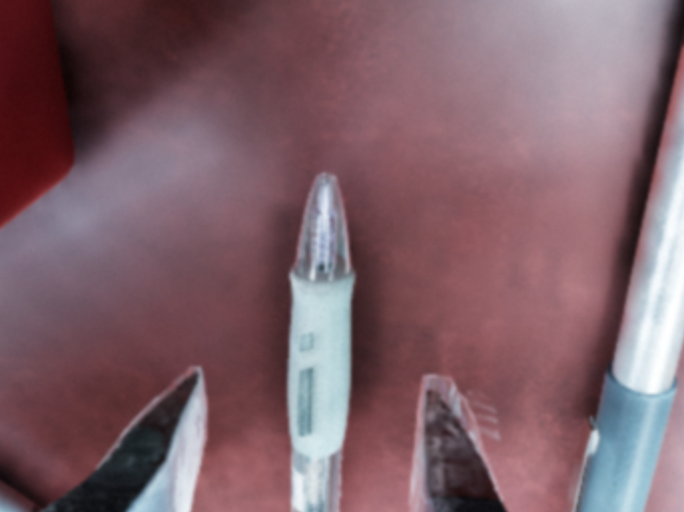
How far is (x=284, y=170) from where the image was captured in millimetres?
125

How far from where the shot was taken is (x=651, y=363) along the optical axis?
11.7 cm

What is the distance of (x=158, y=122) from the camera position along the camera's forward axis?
126 mm

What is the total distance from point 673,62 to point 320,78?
0.171 ft

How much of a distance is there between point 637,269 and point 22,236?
4.26 inches

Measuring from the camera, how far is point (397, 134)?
118 mm

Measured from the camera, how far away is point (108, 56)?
12.1 cm

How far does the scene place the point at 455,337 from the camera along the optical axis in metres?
0.14

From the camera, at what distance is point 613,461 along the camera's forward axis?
5.06 inches

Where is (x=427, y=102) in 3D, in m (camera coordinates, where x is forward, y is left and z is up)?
(0.114, -0.013, 0.024)

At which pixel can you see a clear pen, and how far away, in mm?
[314,375], 132 mm

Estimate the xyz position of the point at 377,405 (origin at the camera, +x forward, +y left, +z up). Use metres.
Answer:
(0.147, -0.007, -0.028)

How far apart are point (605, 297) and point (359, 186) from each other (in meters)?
0.04

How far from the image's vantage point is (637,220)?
117mm
